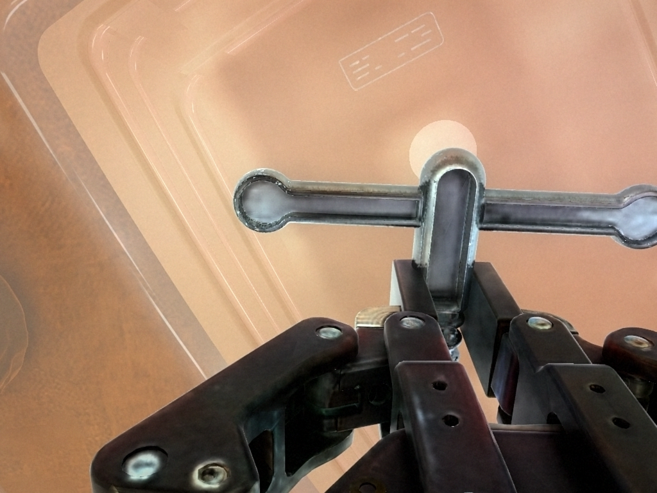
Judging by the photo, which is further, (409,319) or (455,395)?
(409,319)

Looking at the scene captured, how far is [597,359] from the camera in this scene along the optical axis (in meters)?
0.122

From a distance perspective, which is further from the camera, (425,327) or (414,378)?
(425,327)

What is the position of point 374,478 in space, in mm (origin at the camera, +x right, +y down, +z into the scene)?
(7, 33, 84)

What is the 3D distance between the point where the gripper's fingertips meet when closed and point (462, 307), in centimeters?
1.3

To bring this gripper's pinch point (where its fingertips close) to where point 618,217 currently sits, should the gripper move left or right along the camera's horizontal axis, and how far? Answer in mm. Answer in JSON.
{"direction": "right", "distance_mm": 45}

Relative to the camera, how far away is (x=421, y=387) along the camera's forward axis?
95 mm

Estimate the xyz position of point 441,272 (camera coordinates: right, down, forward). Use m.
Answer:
(0.031, 0.007, 0.161)

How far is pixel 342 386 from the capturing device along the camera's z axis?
0.390ft

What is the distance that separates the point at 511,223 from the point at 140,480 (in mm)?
112

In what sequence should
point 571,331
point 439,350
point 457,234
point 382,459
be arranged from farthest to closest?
point 457,234, point 571,331, point 439,350, point 382,459

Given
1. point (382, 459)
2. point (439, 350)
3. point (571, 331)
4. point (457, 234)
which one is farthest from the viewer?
point (457, 234)

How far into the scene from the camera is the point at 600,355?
4.87 inches

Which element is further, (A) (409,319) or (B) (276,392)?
(A) (409,319)

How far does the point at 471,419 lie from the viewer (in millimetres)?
87

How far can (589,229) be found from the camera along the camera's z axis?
15.2 centimetres

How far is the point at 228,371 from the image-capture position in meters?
0.104

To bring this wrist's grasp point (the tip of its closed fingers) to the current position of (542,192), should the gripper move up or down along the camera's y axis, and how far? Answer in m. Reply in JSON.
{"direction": "up", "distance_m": 0.028}

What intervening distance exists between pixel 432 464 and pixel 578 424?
0.026 m

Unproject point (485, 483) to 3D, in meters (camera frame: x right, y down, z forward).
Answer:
(0.020, 0.031, 0.075)

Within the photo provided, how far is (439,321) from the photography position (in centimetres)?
16.3

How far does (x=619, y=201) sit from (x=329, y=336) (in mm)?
85

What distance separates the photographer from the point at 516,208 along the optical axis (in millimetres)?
153

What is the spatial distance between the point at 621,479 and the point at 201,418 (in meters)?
0.060

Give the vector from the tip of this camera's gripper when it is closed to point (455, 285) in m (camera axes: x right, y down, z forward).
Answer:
(0.004, -0.003, -0.008)

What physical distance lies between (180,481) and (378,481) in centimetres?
2.8
